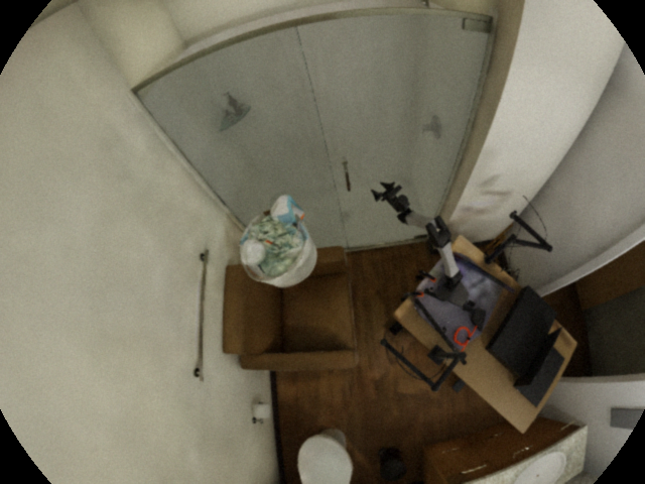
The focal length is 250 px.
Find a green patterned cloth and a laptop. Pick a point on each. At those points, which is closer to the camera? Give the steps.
Green patterned cloth: pixel (285, 246), depth: about 130.9 cm
Laptop: pixel (538, 387), depth: about 90.4 cm
Depths: 90.4 < 130.9
Closer: laptop
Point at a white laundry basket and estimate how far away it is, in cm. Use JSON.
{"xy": [297, 274], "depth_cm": 141.2}
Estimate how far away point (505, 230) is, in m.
1.831
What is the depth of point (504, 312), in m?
1.175
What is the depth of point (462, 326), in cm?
120.0
